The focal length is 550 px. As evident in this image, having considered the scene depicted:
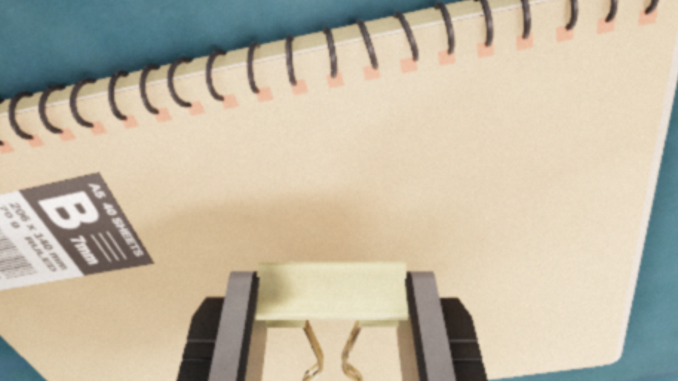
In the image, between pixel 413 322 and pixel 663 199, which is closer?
pixel 413 322

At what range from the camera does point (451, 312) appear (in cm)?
11.8

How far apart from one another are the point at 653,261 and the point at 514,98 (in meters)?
0.092

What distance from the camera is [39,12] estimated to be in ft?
0.399

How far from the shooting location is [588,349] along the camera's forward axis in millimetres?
198

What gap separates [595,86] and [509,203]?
3.9 cm

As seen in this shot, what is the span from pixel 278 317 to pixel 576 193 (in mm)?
87

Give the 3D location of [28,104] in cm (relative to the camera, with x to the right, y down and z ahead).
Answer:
(-7.5, -2.1, 13.0)

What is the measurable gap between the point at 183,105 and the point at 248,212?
0.038m

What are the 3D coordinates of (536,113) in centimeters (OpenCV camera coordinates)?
(4.7, -1.9, 13.1)

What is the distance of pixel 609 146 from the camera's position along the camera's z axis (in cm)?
13.8

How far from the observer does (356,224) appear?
156mm

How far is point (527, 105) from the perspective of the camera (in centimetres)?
13.0

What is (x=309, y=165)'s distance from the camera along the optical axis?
0.462 feet

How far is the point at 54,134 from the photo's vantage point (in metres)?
0.133

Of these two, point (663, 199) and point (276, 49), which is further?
point (663, 199)

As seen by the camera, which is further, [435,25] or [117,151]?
[117,151]
